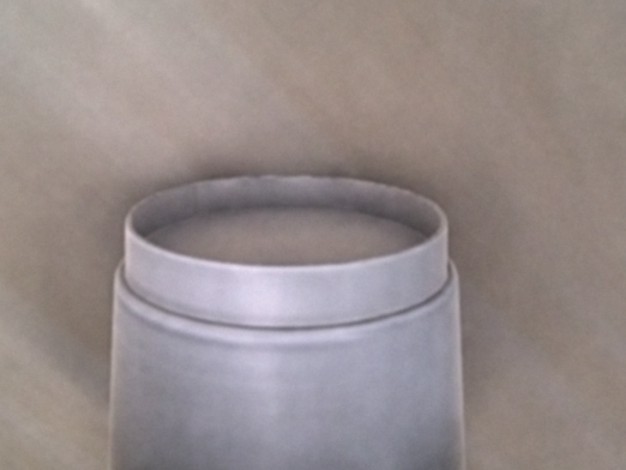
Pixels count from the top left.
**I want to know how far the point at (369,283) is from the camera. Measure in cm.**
Its depth is about 11.0cm.

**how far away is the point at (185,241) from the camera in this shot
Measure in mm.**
138mm, roughly.

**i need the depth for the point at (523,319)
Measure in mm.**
182mm, roughly.

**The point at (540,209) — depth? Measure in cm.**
It's roughly 16.9cm from the lens.

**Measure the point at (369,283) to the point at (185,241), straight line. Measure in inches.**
They're about 1.7in apart.

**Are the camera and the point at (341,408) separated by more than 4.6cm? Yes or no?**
yes

